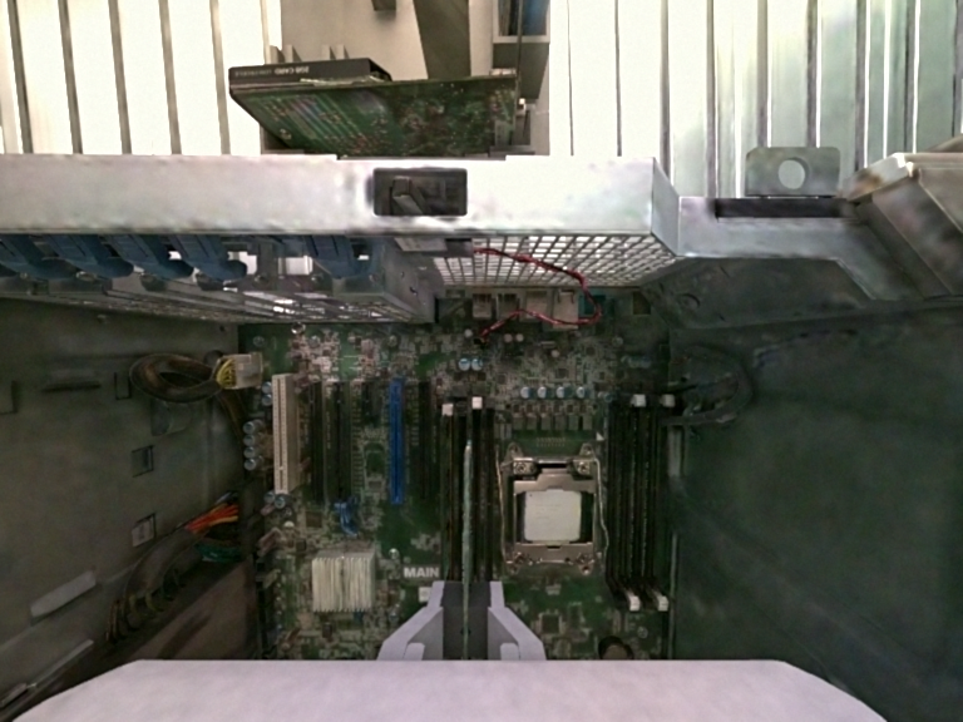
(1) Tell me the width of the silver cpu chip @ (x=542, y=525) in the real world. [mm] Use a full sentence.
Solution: The true width of the silver cpu chip @ (x=542, y=525) is 44 mm.
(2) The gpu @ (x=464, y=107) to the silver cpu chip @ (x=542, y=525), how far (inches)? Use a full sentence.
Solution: The distance of the gpu @ (x=464, y=107) from the silver cpu chip @ (x=542, y=525) is about 10.8 in.
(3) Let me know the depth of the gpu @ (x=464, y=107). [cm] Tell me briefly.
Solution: The gpu @ (x=464, y=107) is at a depth of 15.4 cm.
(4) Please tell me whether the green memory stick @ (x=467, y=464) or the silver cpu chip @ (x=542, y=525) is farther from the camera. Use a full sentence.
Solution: Ranking the green memory stick @ (x=467, y=464) and the silver cpu chip @ (x=542, y=525) by depth, the farther comes out as the silver cpu chip.
